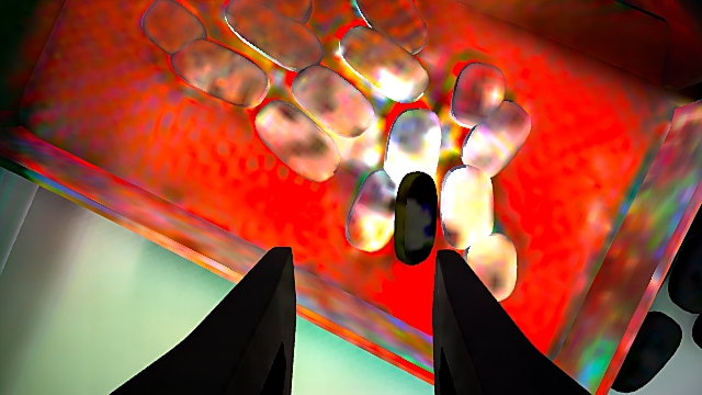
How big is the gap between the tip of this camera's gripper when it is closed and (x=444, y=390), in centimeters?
2.2

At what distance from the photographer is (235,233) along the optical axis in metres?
0.168

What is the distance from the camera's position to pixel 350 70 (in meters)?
0.170

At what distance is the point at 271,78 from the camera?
0.170 metres

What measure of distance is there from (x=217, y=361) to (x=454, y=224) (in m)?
0.092

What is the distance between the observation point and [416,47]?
165 mm

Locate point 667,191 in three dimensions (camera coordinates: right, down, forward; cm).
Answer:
(6.7, -0.1, 15.7)

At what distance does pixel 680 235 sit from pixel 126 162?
11.9 centimetres

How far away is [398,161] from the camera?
0.531 feet

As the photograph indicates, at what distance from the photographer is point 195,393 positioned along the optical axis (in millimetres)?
70

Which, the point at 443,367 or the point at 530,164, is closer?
the point at 443,367

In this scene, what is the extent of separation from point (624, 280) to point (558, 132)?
0.036 metres

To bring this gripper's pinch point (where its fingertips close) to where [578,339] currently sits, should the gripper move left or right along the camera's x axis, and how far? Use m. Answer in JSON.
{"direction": "right", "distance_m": 0.047}

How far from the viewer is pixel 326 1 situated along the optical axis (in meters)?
0.171

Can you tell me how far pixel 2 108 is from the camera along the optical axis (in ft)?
0.549

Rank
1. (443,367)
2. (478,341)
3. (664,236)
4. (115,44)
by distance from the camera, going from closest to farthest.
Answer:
(478,341), (443,367), (664,236), (115,44)

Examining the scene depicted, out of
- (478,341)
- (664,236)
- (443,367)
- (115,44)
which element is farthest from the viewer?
(115,44)

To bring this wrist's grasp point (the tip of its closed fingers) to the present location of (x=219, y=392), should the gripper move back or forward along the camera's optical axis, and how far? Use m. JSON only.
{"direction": "back", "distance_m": 0.047}

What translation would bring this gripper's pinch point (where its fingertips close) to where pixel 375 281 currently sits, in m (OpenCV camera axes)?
(0.003, 0.006, 0.049)

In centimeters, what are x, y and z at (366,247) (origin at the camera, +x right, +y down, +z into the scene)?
(0.3, 1.1, 16.2)

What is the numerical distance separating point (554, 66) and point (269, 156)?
6.7cm

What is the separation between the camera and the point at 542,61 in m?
0.169

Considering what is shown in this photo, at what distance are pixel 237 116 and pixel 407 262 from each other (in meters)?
0.051

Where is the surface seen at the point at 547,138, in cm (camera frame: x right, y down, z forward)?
(4.4, -1.3, 16.7)

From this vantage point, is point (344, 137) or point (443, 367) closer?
point (443, 367)

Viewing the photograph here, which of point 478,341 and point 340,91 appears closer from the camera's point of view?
point 478,341
